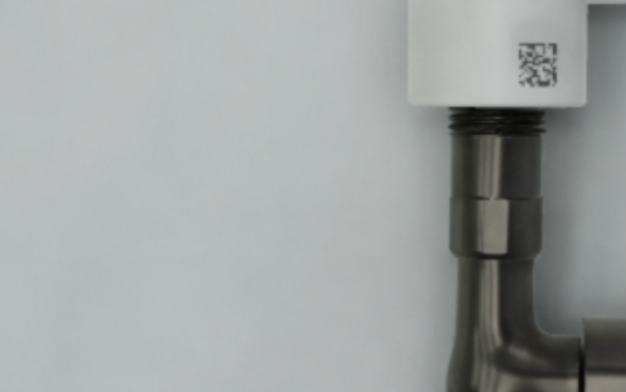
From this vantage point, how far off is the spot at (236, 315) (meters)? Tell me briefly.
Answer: Measured from the camera, the spot at (236, 315) is 0.533 meters away.
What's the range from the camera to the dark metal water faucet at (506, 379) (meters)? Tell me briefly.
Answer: In camera coordinates, the dark metal water faucet at (506, 379) has a depth of 0.506 meters.
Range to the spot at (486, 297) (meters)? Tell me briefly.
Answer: From the viewpoint of this photo, the spot at (486, 297) is 0.508 meters away.
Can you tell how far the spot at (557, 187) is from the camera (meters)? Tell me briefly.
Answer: The spot at (557, 187) appears at a camera distance of 0.535 meters.
